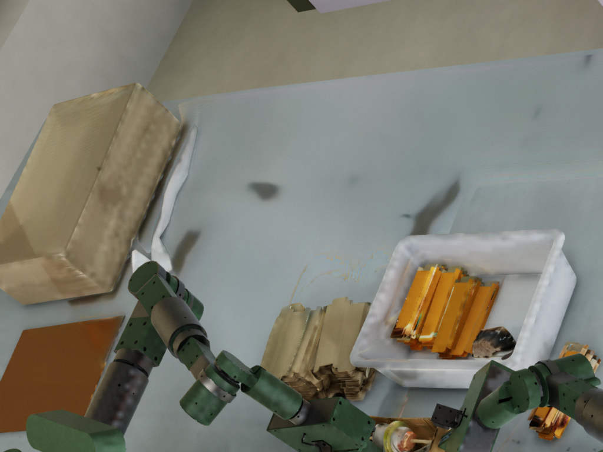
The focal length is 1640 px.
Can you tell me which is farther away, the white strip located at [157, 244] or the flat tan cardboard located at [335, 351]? the white strip
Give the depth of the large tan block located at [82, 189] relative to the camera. 3.20 metres
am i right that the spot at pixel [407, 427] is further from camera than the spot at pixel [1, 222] no
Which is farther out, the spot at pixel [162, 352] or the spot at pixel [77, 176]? the spot at pixel [77, 176]
